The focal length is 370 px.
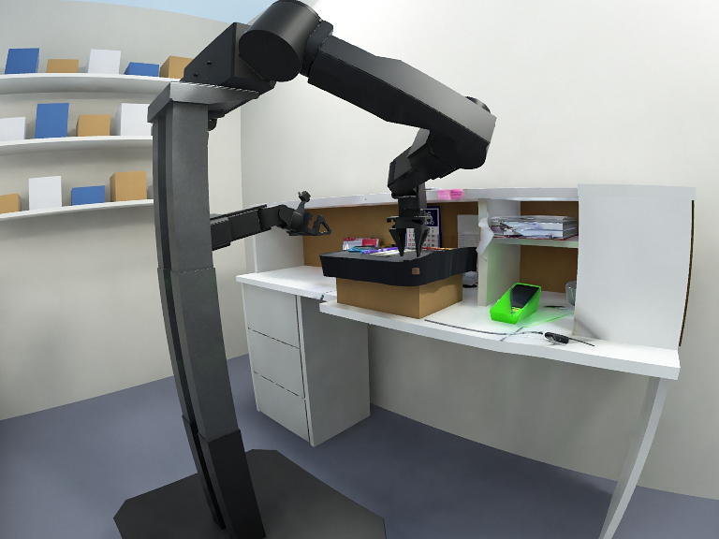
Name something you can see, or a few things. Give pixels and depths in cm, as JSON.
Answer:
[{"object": "black mat", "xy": [334, 265], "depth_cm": 108.1}, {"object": "green card reader", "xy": [520, 294], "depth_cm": 92.9}]

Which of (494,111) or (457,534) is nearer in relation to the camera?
(457,534)

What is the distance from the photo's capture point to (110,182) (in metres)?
1.823

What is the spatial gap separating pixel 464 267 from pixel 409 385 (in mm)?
906

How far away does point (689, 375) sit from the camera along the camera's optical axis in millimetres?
872

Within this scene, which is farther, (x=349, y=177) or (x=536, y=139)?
(x=349, y=177)

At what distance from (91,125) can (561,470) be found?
2.811 m

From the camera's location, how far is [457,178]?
1.424 metres

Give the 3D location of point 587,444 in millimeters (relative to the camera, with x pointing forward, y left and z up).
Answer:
(1151, -888, -684)

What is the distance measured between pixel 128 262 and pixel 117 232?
201 mm

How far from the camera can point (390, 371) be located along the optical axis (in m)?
1.815

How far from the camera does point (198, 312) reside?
2.078ft

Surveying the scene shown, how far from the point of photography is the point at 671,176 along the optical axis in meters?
0.865

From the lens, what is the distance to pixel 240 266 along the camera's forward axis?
262.0 centimetres

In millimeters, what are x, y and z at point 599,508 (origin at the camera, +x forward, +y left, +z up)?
(947, -863, -859)

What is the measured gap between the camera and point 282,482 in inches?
38.94

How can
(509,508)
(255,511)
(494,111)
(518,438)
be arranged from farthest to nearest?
(518,438), (494,111), (509,508), (255,511)

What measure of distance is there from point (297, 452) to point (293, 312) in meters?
0.642
